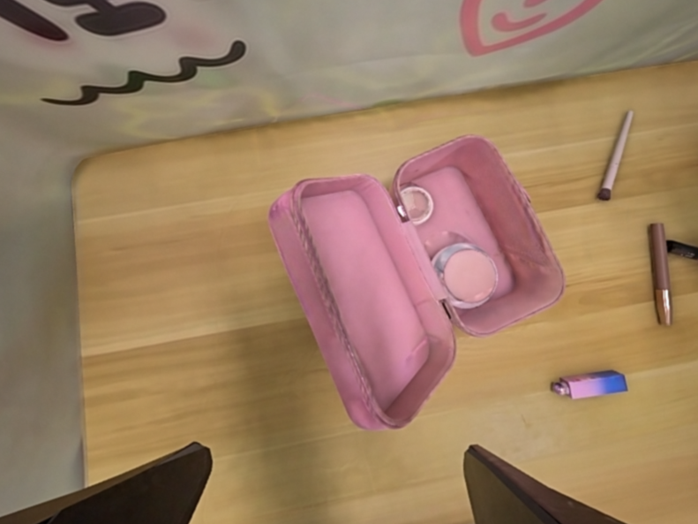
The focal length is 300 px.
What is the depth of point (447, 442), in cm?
35.5
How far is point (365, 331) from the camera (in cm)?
24.9
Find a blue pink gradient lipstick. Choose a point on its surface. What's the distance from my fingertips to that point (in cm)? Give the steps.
Where the fingertips would meet: at (333, 440), depth ≈ 10.0 cm
Blue pink gradient lipstick: at (583, 382), depth ≈ 35.1 cm
Ahead = object depth − fingertip depth = 35.1 − 10.0 = 25.1 cm
Right of the fingertips ≈ 26.2 cm
Down from the fingertips ≈ 11.8 cm
Straight-line distance = √(ahead² + right² + down²) = √(25.1² + 26.2² + 11.8²) = 38.2 cm
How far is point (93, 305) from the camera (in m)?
0.37
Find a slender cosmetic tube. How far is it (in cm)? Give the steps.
Pixel: (664, 309)
Opposite edges: (656, 223), (666, 325)
Apparent size = √((666 − 656)² + (325 − 223)²) = 102 px
Physical size ≈ 12.8 cm
Depth = focal length × physical size ÷ apparent size = 300 × 12.8 ÷ 102 = 37.6 cm
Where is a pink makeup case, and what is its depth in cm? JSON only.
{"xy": [392, 368], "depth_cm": 25.3}
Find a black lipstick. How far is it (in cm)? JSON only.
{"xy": [693, 252], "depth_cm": 37.9}
